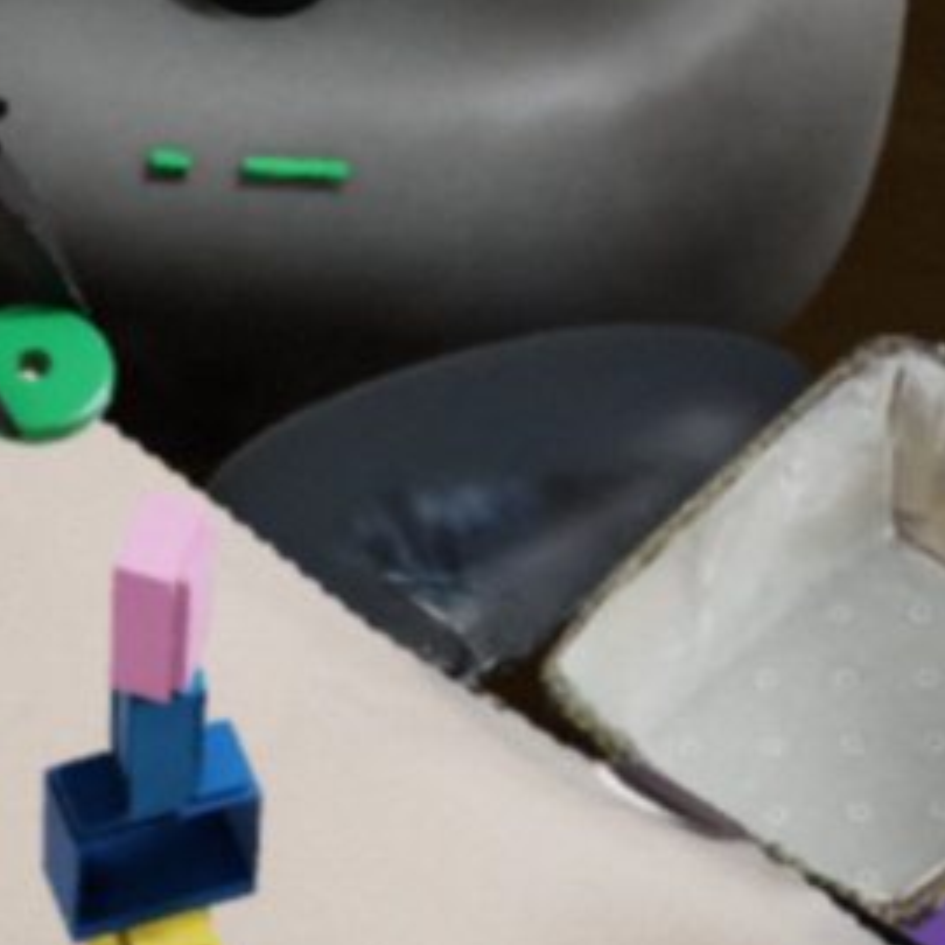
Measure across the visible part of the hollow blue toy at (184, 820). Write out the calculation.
True size: about 7.8 cm
Opposite edges: (42, 861), (262, 799)
Apparent size = sqrt((262 - 42)^2 + (861 - 799)^2) = 229 px
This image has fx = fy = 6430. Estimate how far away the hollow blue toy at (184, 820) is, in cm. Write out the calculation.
Distance = focal length * true size / apparent size = 6430 * 7.8 / 229 = 219.0 cm
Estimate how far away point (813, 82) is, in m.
2.70
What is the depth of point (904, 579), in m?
2.59
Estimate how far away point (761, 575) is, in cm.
255.7
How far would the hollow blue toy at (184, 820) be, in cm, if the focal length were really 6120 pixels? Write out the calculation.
Distance = focal length * true size / apparent size = 6120 * 7.8 / 229 = 208.5 cm
